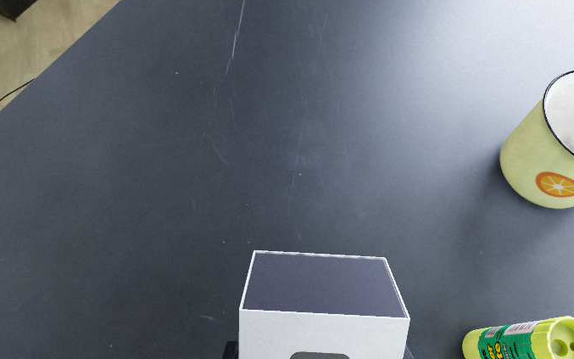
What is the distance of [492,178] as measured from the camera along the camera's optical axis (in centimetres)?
35.3

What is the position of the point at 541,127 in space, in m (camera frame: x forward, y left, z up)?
(0.289, -0.199, 0.040)

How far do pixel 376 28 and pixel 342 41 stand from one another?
44 mm

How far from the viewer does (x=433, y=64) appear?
414mm

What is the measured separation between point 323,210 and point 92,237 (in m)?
0.206

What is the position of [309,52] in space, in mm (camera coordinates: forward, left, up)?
(425, -25, 143)

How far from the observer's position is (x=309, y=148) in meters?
0.373

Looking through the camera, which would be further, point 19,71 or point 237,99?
point 19,71

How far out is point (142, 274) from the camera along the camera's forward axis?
1.070ft

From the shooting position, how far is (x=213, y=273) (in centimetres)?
32.4

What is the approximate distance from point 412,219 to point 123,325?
0.260m

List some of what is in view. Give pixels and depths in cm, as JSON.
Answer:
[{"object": "yellow mug", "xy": [573, 133], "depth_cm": 34.9}, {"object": "green glue stick", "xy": [543, 356], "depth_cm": 19.4}]

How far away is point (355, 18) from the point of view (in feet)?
1.463

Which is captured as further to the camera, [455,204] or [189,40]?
[189,40]

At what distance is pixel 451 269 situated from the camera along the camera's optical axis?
0.319m

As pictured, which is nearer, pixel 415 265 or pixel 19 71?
pixel 415 265

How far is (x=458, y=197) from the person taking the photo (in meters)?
0.346

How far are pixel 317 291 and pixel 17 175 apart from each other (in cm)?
34.8
